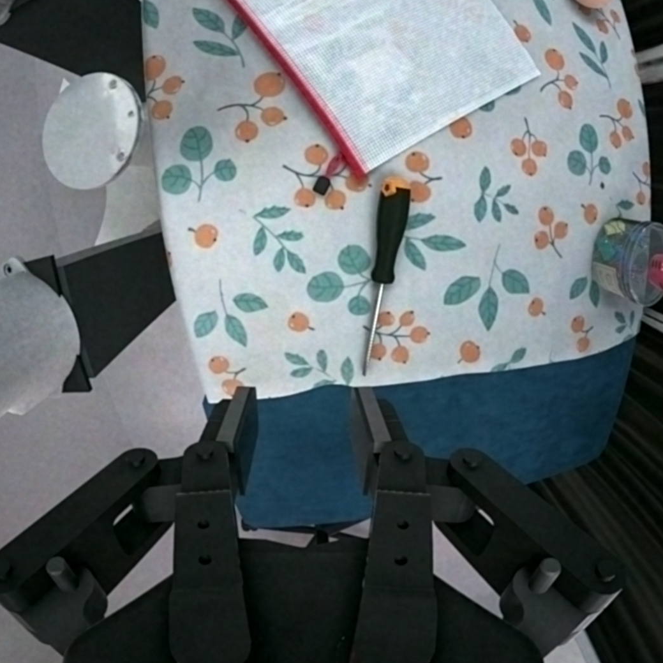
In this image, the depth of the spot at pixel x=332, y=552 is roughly seven centimetres.
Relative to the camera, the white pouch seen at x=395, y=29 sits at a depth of twenty-six centimetres.
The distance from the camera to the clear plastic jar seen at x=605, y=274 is thirty-five centimetres.
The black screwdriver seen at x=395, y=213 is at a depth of thirty-one centimetres.
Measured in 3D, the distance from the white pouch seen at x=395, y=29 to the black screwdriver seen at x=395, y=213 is nineteen centimetres.
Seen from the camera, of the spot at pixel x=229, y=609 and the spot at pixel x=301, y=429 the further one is the spot at pixel x=301, y=429.
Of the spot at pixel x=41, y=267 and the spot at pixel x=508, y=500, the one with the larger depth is the spot at pixel x=41, y=267.
